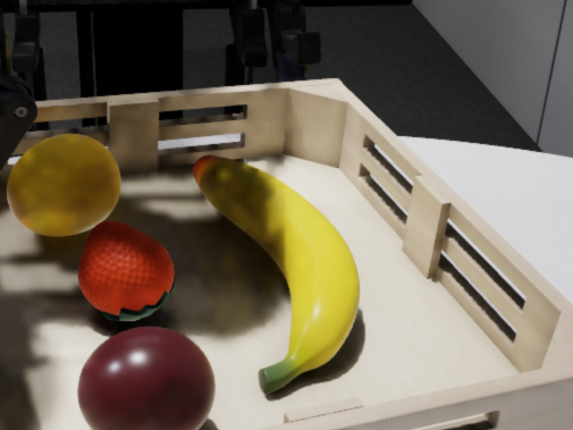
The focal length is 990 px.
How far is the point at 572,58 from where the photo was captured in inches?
82.28

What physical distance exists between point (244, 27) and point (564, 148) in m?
1.502

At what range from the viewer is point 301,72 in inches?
30.80

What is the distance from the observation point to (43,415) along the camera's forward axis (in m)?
0.420

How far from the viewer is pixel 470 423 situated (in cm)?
39.9

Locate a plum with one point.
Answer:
(179,399)

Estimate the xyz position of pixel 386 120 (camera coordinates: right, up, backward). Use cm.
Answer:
(24.0, 22.6, -237.1)

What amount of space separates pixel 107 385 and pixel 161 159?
0.257m

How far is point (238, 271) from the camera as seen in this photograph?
0.527 metres

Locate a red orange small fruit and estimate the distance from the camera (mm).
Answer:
[121, 252], 460 mm

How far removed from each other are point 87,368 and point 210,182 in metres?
0.189

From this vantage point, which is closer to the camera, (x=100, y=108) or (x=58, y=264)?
(x=58, y=264)

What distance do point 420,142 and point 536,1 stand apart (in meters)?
1.671

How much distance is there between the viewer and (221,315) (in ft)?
1.614

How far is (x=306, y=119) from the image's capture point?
0.631 metres

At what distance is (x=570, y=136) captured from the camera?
212.4cm

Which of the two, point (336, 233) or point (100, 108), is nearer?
point (336, 233)

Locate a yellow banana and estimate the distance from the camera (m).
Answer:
(333, 306), 0.458 m

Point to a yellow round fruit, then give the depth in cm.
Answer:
(50, 188), 50.4 cm

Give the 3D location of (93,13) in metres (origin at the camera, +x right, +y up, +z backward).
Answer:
(-0.169, 0.177, -0.862)

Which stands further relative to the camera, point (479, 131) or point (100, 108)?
point (479, 131)
